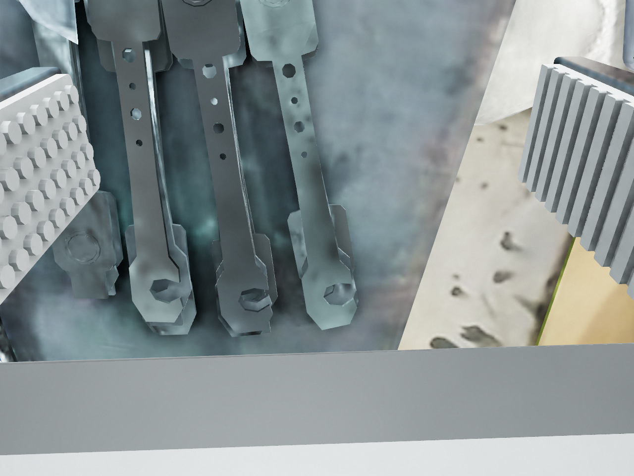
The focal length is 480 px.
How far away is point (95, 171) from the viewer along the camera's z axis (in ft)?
0.296

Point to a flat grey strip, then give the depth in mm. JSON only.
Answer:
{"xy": [150, 245], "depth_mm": 220}

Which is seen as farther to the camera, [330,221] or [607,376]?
[330,221]

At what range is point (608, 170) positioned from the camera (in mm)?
66

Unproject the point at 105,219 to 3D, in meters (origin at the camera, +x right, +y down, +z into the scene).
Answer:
(-0.096, -0.008, 0.218)

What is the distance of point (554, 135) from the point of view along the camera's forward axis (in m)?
0.080

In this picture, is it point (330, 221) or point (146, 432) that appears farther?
point (330, 221)

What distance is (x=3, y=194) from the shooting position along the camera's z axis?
63 mm

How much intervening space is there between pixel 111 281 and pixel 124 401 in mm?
229

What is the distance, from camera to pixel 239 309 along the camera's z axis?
0.231 meters

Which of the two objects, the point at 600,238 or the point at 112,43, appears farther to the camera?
the point at 112,43

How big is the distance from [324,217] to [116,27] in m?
0.115

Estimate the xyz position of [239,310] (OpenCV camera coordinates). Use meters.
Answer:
(-0.037, 0.035, 0.231)

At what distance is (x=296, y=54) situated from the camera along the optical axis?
196mm

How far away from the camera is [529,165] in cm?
9.1

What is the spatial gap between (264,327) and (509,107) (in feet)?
0.537

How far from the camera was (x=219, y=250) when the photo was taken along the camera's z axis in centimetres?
22.7

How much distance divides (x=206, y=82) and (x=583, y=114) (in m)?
0.158
